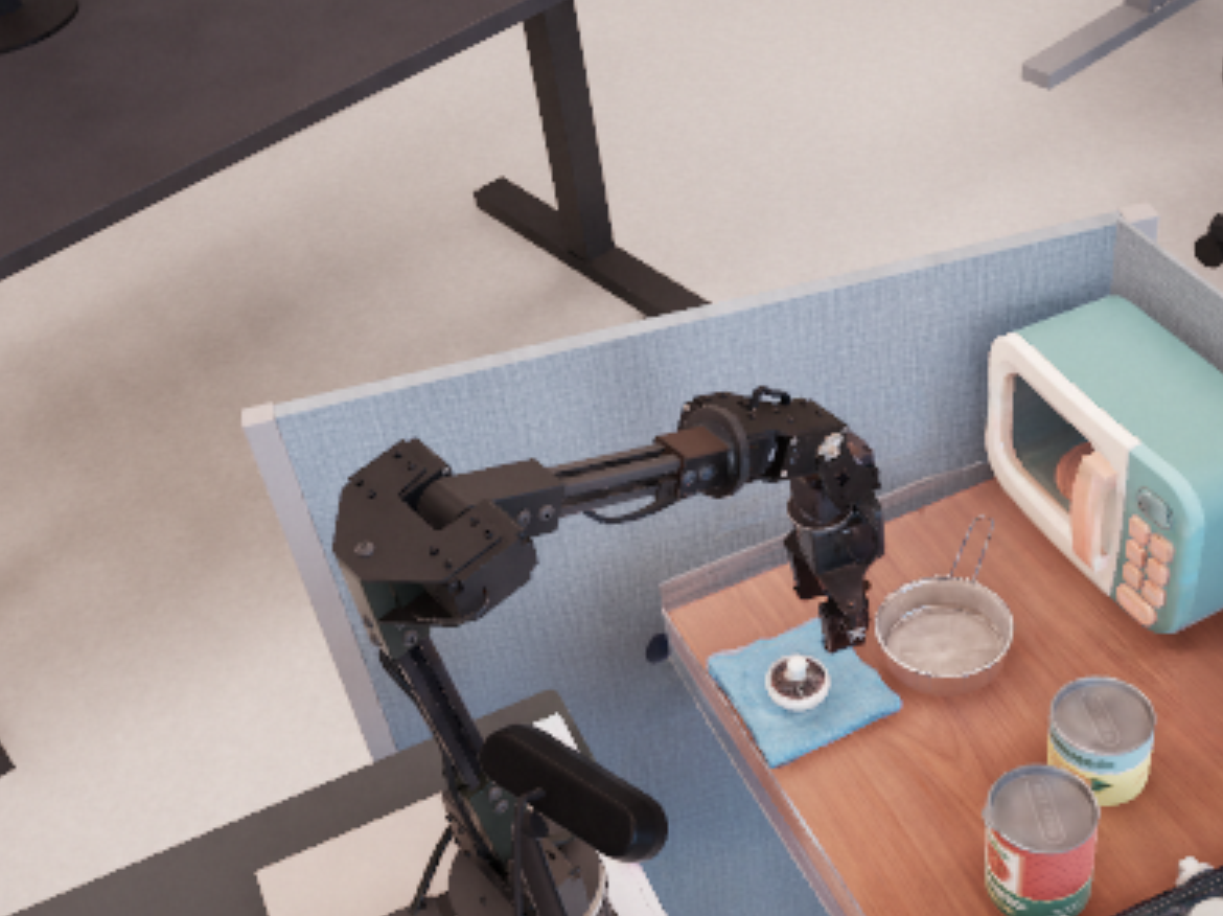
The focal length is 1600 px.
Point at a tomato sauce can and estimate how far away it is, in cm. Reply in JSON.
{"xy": [1048, 854], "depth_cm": 95.1}
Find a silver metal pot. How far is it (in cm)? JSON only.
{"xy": [926, 641], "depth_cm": 118.5}
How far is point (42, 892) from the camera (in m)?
2.043
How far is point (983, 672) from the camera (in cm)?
113.1
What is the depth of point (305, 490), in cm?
123.9
